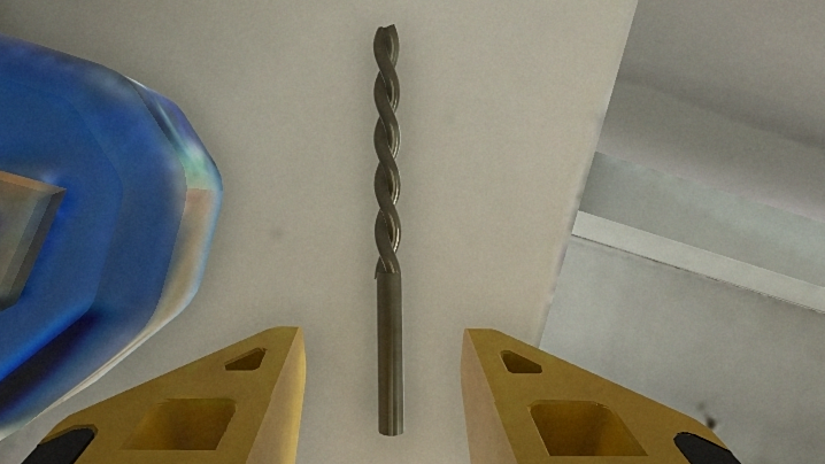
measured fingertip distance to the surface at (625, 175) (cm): 9.1
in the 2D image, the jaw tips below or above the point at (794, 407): above
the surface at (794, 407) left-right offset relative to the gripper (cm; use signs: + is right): 22.8
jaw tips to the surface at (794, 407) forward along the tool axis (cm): 11.7
